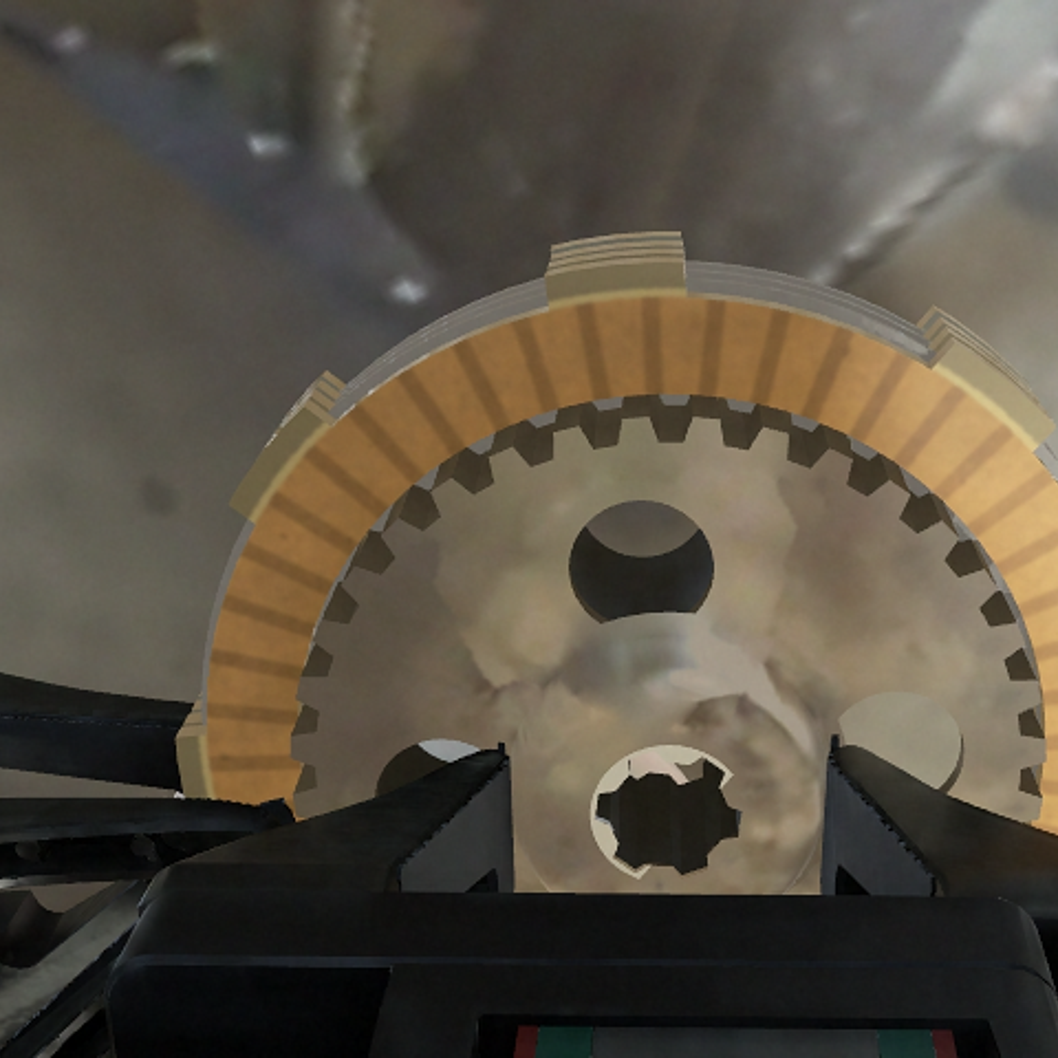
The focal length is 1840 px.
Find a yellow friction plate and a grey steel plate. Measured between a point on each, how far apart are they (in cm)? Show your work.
Yellow friction plate: pixel (911, 408), depth ≈ 21.1 cm
Grey steel plate: pixel (929, 353), depth ≈ 21.2 cm
Gap in the image plane ≈ 0.7 cm
Depth gap = 21.2 − 21.1 = 0.1 cm
Straight-line distance = √(gap in the image plane² + depth gap²) = √(0.7² + 0.1²) = 0.7 cm
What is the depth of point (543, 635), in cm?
21.3
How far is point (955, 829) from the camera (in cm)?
16.2
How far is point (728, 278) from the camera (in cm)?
21.4
